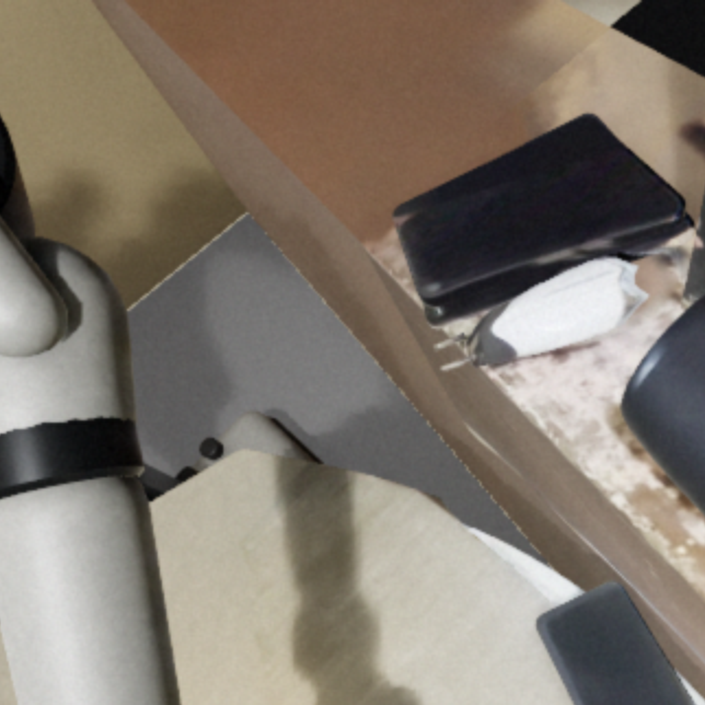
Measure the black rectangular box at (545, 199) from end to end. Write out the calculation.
Actual size ≈ 16.0 cm
Edge pixels: (403, 247), (647, 166)
Size in pixels = sqrt((647 - 403)^2 + (247 - 166)^2) = 257 px
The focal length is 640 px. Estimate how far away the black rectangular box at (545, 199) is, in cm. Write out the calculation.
Distance from the camera = focal length * actual size / size in pixels = 640 * 16.0 / 257 = 39.8 cm
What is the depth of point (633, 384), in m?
0.301
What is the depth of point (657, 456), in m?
0.303
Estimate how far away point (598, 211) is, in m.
0.396
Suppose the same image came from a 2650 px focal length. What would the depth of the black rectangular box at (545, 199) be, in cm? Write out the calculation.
Distance from the camera = focal length * actual size / size in pixels = 2650 * 16.0 / 257 = 165.0 cm
